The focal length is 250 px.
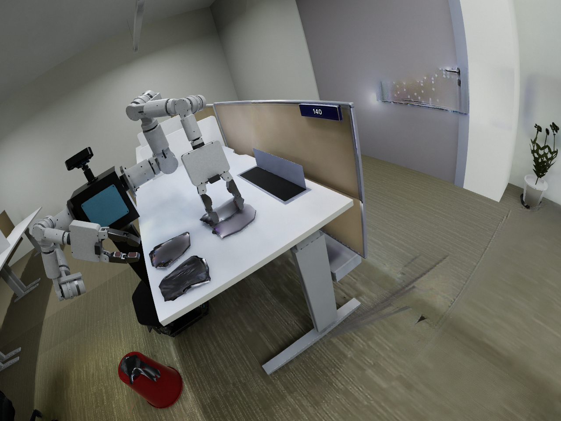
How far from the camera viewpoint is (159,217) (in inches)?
48.61

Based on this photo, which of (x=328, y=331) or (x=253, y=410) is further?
(x=328, y=331)

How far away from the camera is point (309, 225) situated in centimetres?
87.6

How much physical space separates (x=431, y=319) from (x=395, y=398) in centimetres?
49.3

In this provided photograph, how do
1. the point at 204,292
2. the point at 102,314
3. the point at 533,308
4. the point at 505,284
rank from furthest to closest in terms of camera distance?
1. the point at 102,314
2. the point at 505,284
3. the point at 533,308
4. the point at 204,292

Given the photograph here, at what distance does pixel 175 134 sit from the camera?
1.764 metres

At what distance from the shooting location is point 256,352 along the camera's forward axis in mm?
1285

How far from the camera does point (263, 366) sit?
3.845 feet

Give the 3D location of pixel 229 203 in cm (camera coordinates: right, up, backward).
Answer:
(-22.2, 2.9, -107.7)

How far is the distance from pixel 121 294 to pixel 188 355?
3.542 feet

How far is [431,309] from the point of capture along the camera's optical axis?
1.192 m

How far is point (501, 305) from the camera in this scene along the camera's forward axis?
1.014 m

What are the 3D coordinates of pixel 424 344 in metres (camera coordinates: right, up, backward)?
(0.753, -0.698, -1.045)

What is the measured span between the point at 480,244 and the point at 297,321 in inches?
55.05

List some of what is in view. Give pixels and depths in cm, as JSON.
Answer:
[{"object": "trash bag", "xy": [133, 369], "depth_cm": 95.8}, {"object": "blue room number plate", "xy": [309, 110], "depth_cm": 91.5}]

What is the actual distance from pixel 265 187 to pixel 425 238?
4.121ft

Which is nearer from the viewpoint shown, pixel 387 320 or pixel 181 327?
pixel 387 320

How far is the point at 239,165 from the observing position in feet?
5.001
